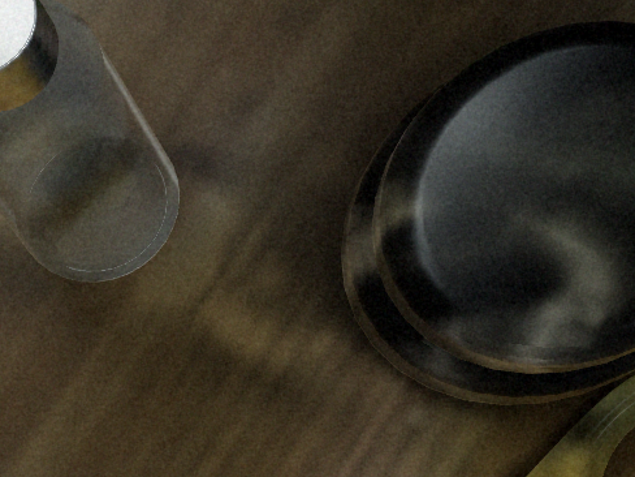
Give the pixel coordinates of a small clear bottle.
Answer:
[30,155]

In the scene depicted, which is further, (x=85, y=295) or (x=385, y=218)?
(x=85, y=295)

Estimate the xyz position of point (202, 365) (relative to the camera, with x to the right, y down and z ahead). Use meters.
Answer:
(-0.023, 0.025, 0.730)

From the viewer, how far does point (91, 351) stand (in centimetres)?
73.6

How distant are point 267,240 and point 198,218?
0.015 metres

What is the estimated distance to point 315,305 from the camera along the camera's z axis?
0.730 meters

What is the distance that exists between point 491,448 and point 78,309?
90 mm

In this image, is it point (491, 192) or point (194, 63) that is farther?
point (194, 63)

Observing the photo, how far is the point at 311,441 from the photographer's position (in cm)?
72.0

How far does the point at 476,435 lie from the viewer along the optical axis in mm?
714

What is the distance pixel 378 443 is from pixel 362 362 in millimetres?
17

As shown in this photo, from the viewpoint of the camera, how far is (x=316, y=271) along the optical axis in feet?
2.404

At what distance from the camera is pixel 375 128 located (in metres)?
0.741

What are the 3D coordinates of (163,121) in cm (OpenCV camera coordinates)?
(-3.1, -2.4, 75.1)

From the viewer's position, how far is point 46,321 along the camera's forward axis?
0.740m

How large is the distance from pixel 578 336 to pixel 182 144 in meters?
0.116

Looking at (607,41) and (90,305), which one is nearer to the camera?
(607,41)

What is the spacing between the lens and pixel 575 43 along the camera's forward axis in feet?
2.257
